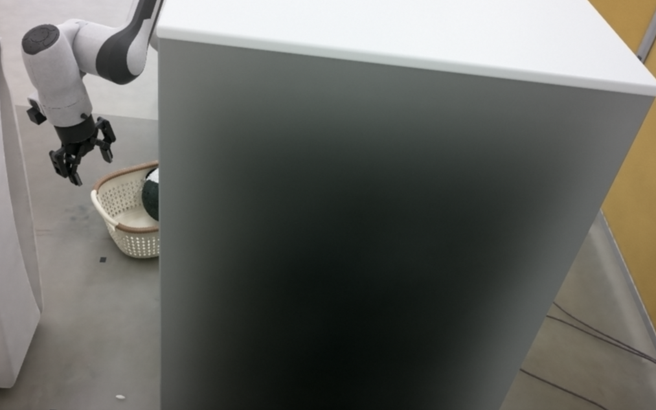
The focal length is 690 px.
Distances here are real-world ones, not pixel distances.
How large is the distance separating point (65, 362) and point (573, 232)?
97.6 centimetres

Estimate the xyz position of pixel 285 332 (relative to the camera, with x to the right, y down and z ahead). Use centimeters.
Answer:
(-6.4, 19.3, 103.8)

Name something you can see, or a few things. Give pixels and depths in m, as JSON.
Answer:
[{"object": "laundry basket", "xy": [133, 235], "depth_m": 1.508}]

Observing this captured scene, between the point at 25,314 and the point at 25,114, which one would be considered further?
the point at 25,114

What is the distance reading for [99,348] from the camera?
4.508ft

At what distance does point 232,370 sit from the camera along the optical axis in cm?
109.0

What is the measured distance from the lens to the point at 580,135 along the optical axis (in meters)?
0.836

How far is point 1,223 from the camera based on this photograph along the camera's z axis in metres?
1.097

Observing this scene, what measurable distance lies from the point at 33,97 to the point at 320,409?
80.9 cm

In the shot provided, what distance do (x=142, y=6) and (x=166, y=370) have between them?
675 millimetres

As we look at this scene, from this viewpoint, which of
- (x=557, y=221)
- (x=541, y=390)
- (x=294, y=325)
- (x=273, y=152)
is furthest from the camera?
(x=541, y=390)

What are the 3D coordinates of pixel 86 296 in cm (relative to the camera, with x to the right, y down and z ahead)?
(-52.1, 19.7, 147.6)

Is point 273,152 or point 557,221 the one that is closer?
point 273,152

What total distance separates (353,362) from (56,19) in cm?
195.0

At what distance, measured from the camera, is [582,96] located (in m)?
0.802

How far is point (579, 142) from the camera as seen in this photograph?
2.764 feet

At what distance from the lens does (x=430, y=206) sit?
897 millimetres

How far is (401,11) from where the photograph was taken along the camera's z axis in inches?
33.73
